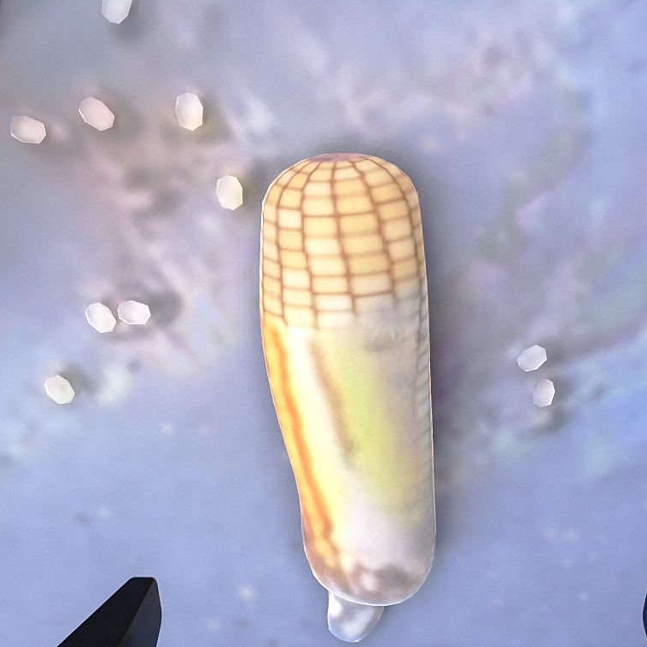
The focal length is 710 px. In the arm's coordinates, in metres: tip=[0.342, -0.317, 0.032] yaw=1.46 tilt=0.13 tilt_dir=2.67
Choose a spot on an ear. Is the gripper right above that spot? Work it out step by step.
Ear: at (356, 480)
Where the gripper would land: (383, 443)
Gap right in the picture ≈ -0.008 m
Gap up in the picture ≈ -0.011 m
Picture right, in the arm's axes = (cos(yaw), sin(yaw)) = (cos(1.46), sin(1.46)) = (0.111, 0.994)
Picture up, in the arm's axes = (-sin(yaw), cos(yaw)) = (-0.994, 0.111)
Move = gap right × picture right + gap up × picture up = -0.008 × (0.111, 0.994) + (-0.011) × (-0.994, 0.111) = (0.010, -0.009) m
Target = tip + move = (0.342, -0.317) + (0.010, -0.009) = (0.352, -0.326) m
Distance to move = √(0.010² + (-0.009)²) = 0.013 m
Lined up (within 0.02 m)? 0.013 < 0.02, so yes
